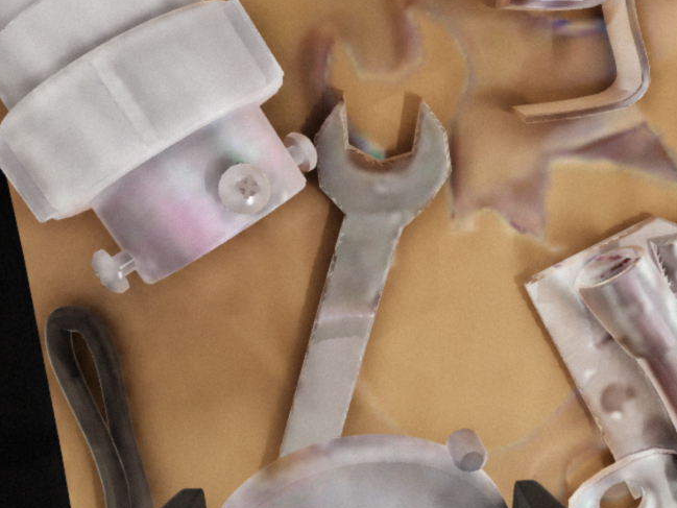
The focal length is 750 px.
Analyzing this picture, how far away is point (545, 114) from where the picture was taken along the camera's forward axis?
117 millimetres

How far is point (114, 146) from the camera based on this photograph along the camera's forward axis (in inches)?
3.72

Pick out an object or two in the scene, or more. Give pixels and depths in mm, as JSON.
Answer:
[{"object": "plastic pipe fitting", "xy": [99, 34], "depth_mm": 96}, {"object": "metal bolt latch", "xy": [668, 354], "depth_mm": 127}, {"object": "steel wrench", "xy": [372, 211], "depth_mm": 133}]

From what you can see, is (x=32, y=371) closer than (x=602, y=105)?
No

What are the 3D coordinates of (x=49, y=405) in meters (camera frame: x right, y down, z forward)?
(-0.138, 0.072, 0.373)

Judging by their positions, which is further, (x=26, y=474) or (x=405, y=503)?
(x=26, y=474)

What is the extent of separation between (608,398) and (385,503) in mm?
68

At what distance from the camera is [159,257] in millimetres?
104

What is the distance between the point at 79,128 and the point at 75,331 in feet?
0.193

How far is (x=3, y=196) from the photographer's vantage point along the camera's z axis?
32.5cm

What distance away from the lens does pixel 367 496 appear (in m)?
0.094

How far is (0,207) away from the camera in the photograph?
322 millimetres

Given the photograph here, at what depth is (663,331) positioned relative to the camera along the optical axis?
0.125m

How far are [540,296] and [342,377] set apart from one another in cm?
4.0

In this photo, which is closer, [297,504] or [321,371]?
[297,504]

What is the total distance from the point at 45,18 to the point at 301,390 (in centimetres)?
7.9

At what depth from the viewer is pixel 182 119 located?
0.311ft

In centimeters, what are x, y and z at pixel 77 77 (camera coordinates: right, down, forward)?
(-3.1, -2.1, 9.3)
